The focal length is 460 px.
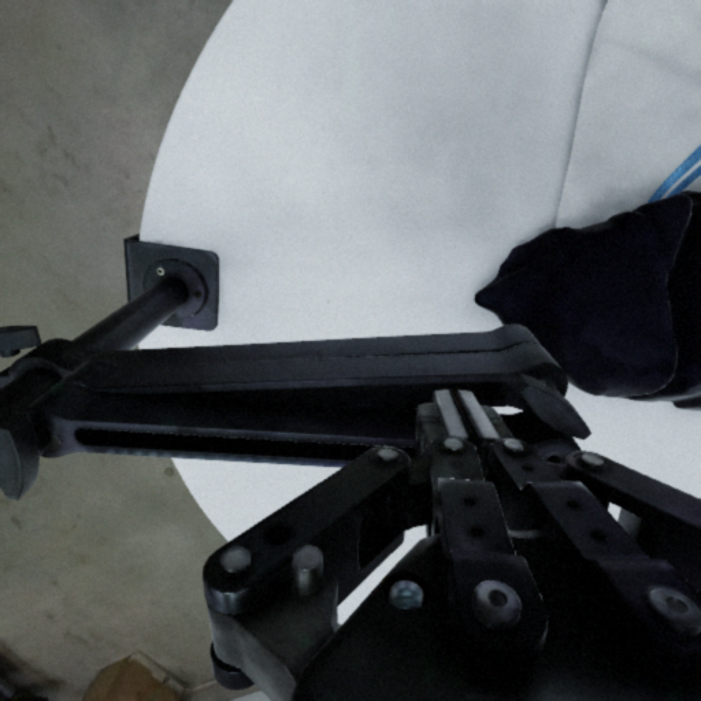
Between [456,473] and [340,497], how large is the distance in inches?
1.16

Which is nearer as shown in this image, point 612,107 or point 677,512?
point 677,512

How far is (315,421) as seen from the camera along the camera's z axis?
0.671 ft

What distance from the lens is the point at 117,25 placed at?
938 millimetres

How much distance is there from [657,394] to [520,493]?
353 mm

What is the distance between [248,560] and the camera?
0.083 meters

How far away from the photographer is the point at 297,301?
42.9 centimetres

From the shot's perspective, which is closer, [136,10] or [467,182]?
[467,182]

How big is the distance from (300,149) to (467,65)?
14.1 cm

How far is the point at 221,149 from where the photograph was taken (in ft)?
1.237

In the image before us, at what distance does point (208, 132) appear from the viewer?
0.372 metres

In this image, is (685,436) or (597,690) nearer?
(597,690)

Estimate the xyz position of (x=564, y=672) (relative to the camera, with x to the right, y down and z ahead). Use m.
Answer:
(0.031, 0.046, 0.066)

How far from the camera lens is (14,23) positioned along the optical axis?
3.096ft

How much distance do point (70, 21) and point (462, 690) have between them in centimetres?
127.2

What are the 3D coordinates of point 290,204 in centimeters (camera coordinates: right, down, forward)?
(-5.1, -12.4, 39.3)

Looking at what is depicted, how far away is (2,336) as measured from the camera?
0.250 meters
